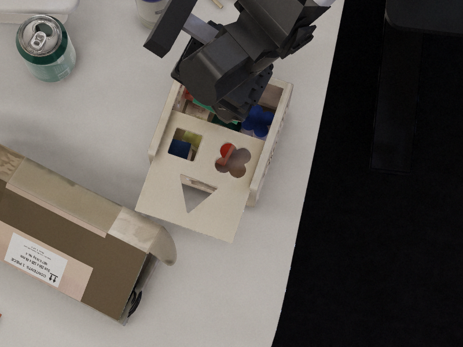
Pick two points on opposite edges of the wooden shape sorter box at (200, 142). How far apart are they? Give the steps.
Actual size ≈ 14.4 cm
Edges: (156, 127), (269, 166)
Size in the image = √((269 - 156)² + (166 - 127)²) = 120 px
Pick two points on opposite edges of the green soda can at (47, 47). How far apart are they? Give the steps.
Actual size ≈ 6.4 cm
Edges: (23, 59), (69, 37)
Size in the image = √((69 - 23)² + (59 - 37)²) = 51 px
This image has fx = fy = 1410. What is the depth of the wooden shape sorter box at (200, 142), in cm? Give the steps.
Distance from the camera = focal length × actual size / size in the image = 1410 × 14.4 / 120 = 169.2 cm
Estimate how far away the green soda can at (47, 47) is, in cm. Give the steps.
Distance from the camera = focal length × actual size / size in the image = 1410 × 6.4 / 51 = 176.9 cm
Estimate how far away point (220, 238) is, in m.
1.683
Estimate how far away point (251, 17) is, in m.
1.490
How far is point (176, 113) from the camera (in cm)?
171.3
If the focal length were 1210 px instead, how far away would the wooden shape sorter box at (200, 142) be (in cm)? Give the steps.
Distance from the camera = focal length × actual size / size in the image = 1210 × 14.4 / 120 = 145.2 cm
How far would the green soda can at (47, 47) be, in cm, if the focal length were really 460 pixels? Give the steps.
Distance from the camera = focal length × actual size / size in the image = 460 × 6.4 / 51 = 57.7 cm
